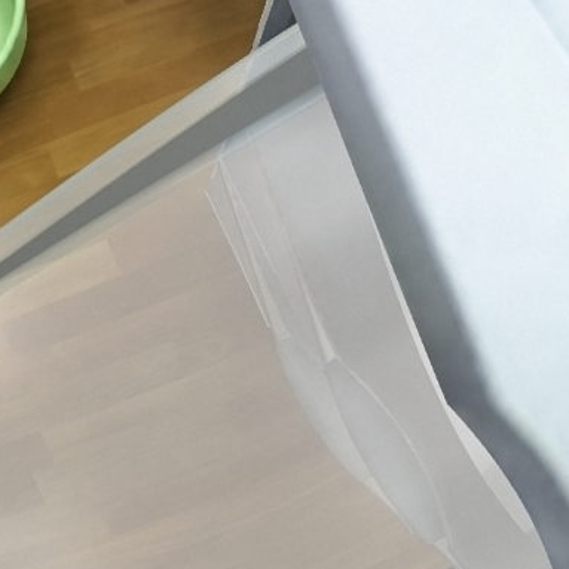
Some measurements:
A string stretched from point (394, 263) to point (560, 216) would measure 33 mm.
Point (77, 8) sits 375 mm from the camera.
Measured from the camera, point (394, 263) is 106 mm away.
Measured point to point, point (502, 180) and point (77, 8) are 385 mm apart.
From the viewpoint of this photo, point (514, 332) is 97 mm away.
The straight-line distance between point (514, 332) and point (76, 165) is 345 mm.
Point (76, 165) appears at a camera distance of 375 mm.
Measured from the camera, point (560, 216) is 99 mm away.
